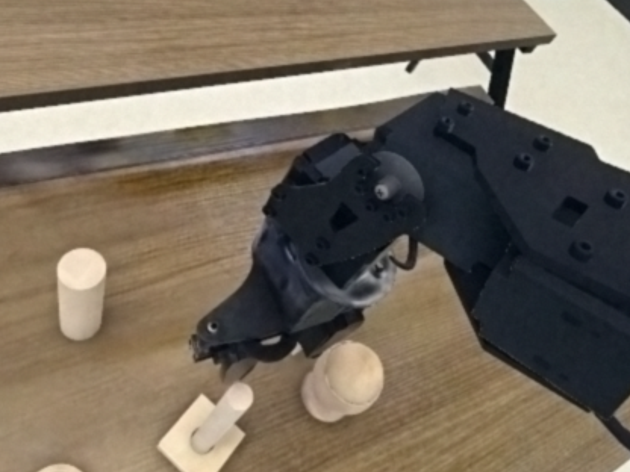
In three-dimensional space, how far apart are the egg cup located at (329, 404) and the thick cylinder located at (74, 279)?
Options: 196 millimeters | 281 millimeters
196 millimeters
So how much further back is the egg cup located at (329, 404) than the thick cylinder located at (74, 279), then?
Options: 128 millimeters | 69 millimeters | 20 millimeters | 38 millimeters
69 millimeters
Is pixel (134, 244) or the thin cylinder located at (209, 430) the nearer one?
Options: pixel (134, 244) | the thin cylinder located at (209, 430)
the thin cylinder located at (209, 430)
